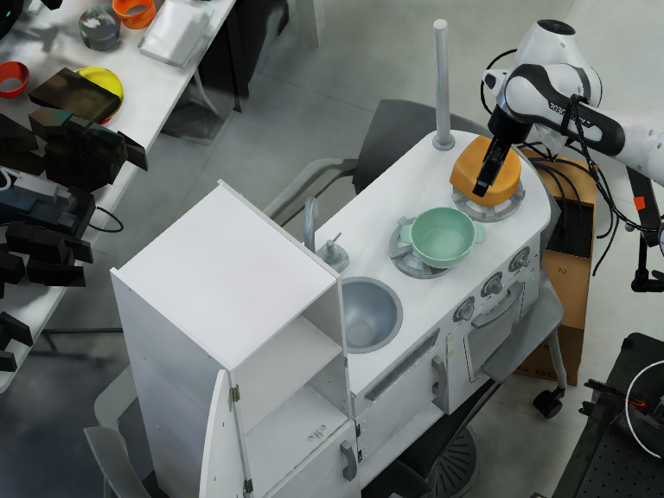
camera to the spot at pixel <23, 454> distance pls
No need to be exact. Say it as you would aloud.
five hundred twenty-five centimetres
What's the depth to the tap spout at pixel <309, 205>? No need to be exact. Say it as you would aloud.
four hundred forty-eight centimetres
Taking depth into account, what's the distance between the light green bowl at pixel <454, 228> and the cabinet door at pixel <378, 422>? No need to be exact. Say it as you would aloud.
thirty-eight centimetres
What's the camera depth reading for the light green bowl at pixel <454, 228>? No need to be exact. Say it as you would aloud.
four hundred fifty-nine centimetres
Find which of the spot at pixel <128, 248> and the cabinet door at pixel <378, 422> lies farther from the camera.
the spot at pixel <128, 248>
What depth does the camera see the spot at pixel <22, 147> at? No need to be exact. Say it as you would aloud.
five hundred seven centimetres
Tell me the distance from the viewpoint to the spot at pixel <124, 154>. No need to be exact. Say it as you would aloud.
four hundred ninety-seven centimetres
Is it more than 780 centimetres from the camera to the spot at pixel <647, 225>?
no
